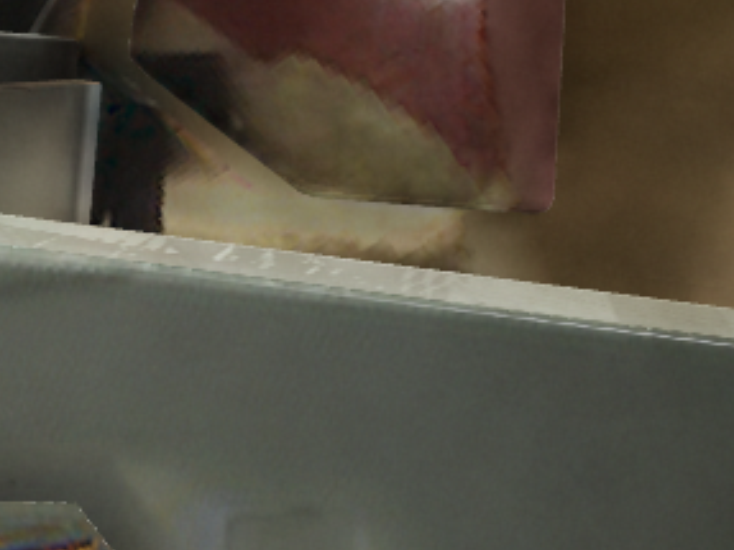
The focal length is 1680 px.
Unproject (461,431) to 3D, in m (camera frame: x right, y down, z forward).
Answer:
(0.016, 0.026, 0.281)

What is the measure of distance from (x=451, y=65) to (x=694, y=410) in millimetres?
681

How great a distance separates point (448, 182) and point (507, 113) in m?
0.051

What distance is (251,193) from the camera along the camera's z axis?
41.88 inches

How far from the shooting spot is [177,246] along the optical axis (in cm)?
30.7

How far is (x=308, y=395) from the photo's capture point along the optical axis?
282 mm

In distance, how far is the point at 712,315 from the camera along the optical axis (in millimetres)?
301

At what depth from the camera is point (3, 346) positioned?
0.285 metres

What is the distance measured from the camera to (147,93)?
1061mm

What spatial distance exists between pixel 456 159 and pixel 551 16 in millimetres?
95

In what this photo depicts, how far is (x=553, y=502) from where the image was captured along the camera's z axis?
0.281m

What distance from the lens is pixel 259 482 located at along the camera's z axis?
0.934ft

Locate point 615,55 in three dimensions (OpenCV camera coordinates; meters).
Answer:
(0.153, -0.135, 1.035)

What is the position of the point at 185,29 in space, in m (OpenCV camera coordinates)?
(-0.101, -0.137, 0.953)

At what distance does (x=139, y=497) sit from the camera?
0.940ft
